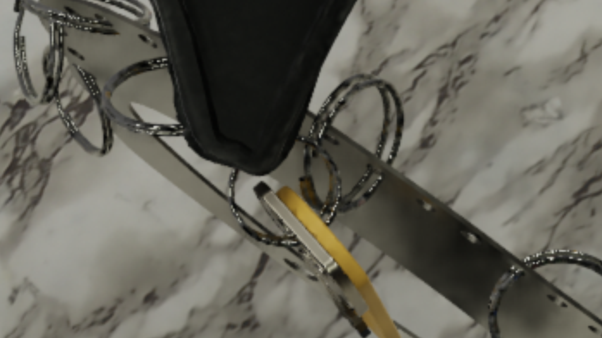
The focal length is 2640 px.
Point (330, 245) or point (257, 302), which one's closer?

Point (330, 245)

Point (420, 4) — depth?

73.2 centimetres

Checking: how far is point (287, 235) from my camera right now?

41.9 centimetres

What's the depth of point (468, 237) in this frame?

43.8 centimetres

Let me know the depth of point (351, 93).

41.5 centimetres

